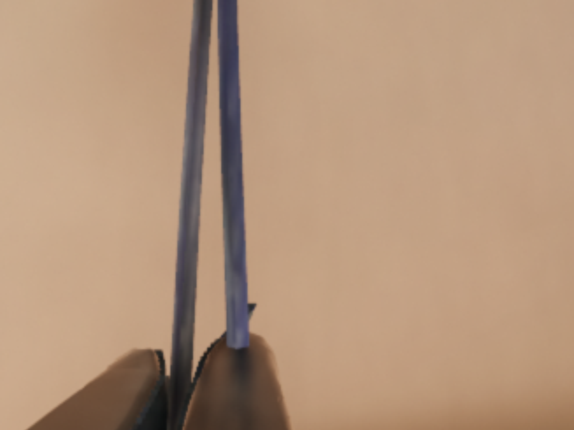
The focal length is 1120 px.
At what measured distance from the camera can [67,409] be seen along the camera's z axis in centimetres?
8.0

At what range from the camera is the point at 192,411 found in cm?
7.5

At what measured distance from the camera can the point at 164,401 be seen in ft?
0.291

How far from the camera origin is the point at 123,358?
0.302 ft

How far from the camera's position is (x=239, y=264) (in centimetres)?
9.2

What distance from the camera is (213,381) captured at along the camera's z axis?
0.265 ft

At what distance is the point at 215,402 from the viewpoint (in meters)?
0.076

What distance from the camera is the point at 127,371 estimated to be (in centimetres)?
8.9
